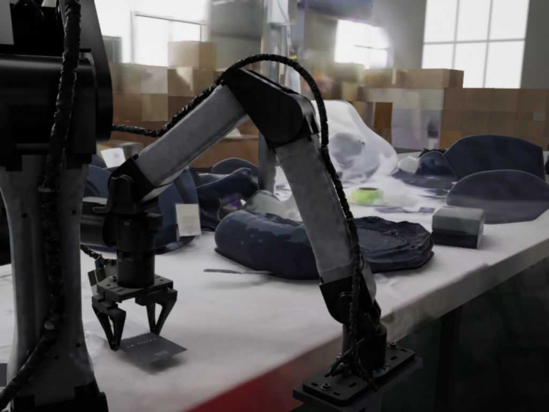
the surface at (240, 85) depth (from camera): 0.75 m
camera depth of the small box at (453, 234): 1.61 m
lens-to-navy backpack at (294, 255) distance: 1.24 m
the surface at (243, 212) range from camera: 1.43 m
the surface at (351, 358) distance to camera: 0.80 m
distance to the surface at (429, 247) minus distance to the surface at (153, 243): 0.54 m
